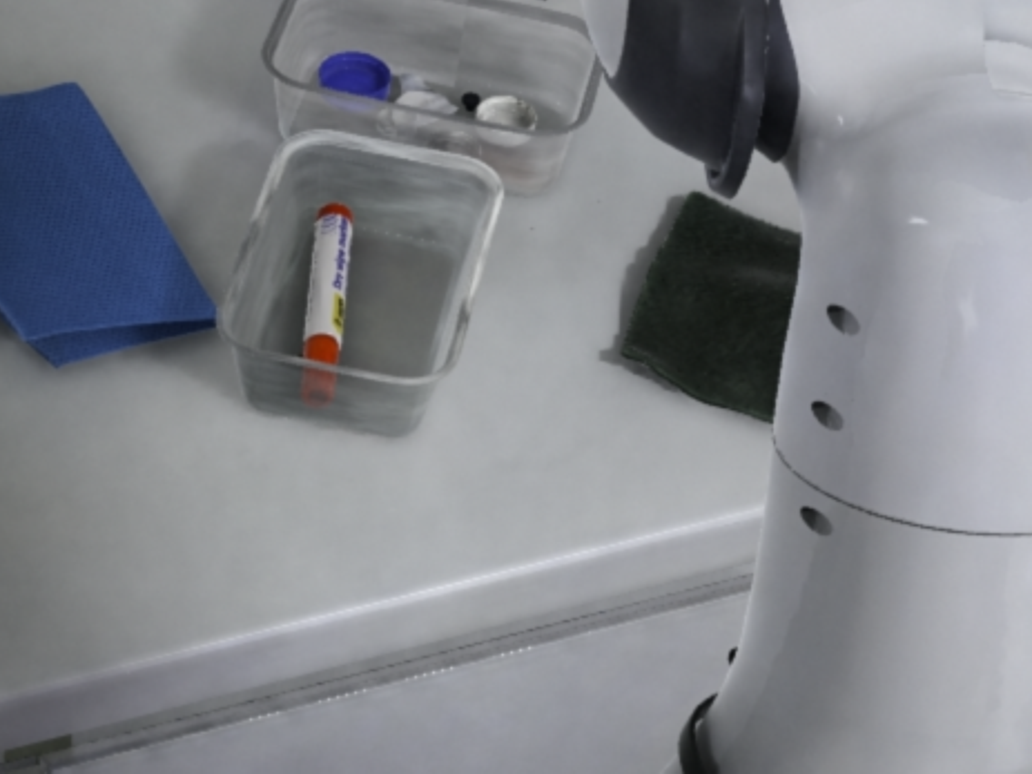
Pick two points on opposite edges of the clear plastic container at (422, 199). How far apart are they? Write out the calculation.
Actual span ≈ 11.8 cm
Opposite edges: (238, 250), (472, 313)
Apparent span = √((472 − 238)² + (313 − 250)²) = 242 px
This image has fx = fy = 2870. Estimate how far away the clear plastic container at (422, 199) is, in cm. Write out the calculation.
Depth = focal length × actual span / apparent span = 2870 × 11.8 / 242 = 139.9 cm
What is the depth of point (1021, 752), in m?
0.827
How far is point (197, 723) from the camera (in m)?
1.309
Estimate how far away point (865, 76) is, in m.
0.823
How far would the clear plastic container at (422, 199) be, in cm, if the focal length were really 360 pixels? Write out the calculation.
Depth = focal length × actual span / apparent span = 360 × 11.8 / 242 = 17.6 cm
